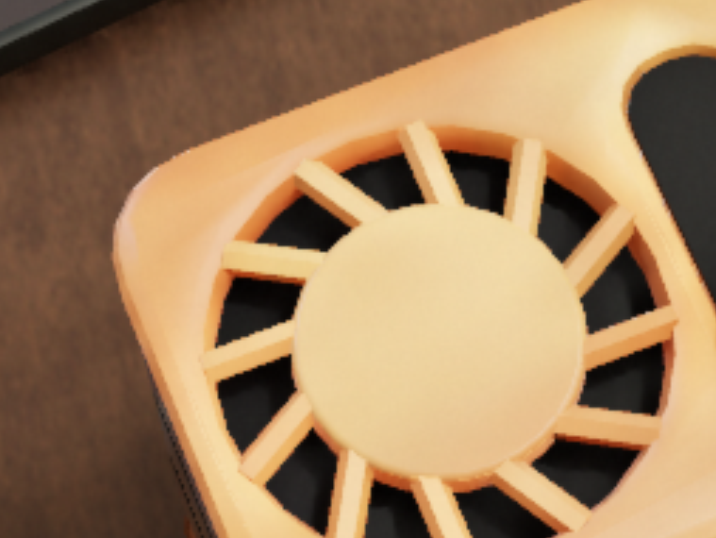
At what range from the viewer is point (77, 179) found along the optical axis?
44.4 centimetres

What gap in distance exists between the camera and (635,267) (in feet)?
1.103

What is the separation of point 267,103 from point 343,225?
111 mm

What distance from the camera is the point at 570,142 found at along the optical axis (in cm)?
33.3

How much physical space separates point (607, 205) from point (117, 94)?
132 mm

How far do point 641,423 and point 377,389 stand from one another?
0.026 m

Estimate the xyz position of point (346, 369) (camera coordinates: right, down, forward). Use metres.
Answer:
(-0.001, 0.010, 0.324)

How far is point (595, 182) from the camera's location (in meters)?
0.332

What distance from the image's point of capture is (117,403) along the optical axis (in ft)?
1.419

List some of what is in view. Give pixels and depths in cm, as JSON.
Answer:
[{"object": "black orange box", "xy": [493, 267], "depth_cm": 32.8}]

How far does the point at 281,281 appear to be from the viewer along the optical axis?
13.03 inches

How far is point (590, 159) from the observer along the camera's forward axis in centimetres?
33.2

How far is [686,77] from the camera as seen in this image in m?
0.337

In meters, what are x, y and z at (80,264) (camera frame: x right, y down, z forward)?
(-0.038, -0.001, 0.440)

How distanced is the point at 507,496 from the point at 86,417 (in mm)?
116
